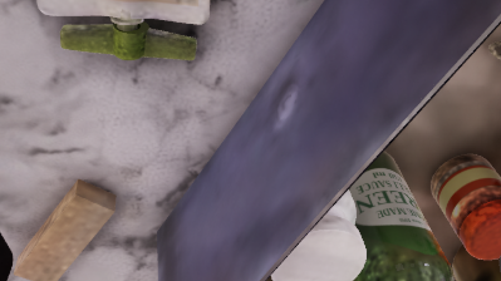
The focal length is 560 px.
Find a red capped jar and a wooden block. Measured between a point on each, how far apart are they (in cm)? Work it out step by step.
Red capped jar: at (458, 176), depth ≈ 35.0 cm
Wooden block: at (39, 266), depth ≈ 34.2 cm
Offset across the image ≈ 26.4 cm
Depth offset = 35.0 - 34.2 = 0.8 cm
Straight-line distance = √(offset across the image² + depth offset²) = √(26.4² + 0.8²) = 26.4 cm
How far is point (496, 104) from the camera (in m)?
0.347
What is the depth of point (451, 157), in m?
0.365
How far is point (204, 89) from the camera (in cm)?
31.0
